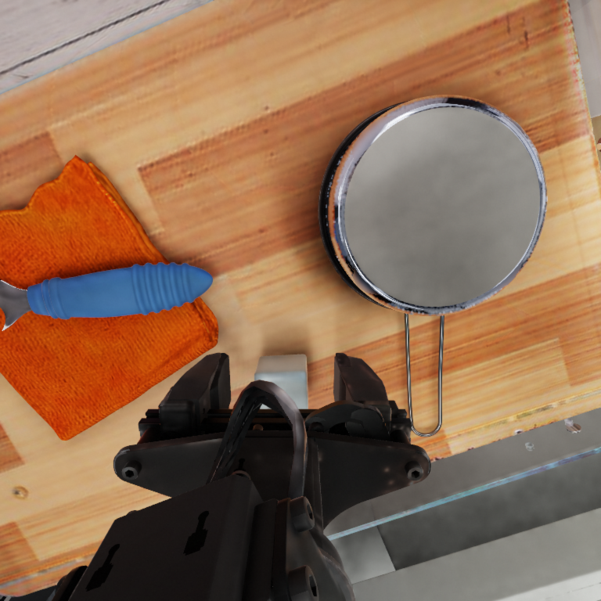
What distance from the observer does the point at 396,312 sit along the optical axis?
0.652ft

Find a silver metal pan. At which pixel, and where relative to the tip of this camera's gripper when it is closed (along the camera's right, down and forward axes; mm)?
[418, 206], offset (56, -74, -32)

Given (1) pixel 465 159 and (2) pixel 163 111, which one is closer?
(1) pixel 465 159

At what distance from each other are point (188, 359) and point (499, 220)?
0.507ft

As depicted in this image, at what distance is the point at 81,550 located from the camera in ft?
0.77

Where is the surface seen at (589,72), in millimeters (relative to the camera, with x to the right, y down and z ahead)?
(127, -100, 171)

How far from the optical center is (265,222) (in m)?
0.19

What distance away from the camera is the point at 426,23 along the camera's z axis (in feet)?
0.55

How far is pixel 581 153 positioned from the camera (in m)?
0.18

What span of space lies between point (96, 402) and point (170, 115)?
14.8 centimetres

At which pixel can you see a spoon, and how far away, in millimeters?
(151, 296), 178 millimeters

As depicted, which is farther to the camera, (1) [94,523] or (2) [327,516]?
(1) [94,523]

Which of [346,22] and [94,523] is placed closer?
[346,22]

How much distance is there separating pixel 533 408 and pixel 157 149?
0.23 m

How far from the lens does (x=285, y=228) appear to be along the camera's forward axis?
0.19m

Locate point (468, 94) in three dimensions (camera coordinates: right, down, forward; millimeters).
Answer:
(75, -93, 175)

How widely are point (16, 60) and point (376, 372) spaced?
21.2 cm

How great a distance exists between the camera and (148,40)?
6.72 inches

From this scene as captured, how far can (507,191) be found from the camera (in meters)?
0.15
